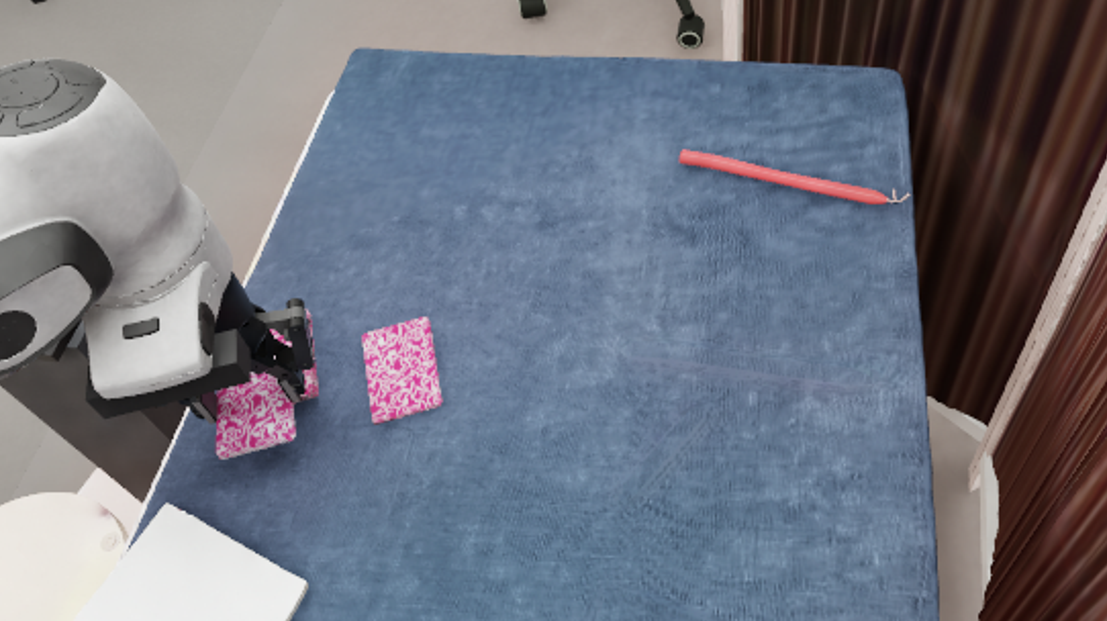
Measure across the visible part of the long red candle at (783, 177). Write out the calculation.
Physical span ≈ 20.9 cm
Edge pixels: (680, 157), (902, 201)
Span in pixels = √((902 − 680)² + (201 − 157)²) = 226 px
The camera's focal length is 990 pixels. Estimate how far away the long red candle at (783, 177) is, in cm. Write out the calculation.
Distance = focal length × physical span ÷ span in pixels = 990 × 20.9 ÷ 226 = 91.6 cm
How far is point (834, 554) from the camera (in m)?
0.715
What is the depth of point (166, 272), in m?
0.591
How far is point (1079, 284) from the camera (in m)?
1.024
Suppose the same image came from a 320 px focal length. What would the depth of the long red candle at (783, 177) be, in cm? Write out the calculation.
Distance = focal length × physical span ÷ span in pixels = 320 × 20.9 ÷ 226 = 29.6 cm
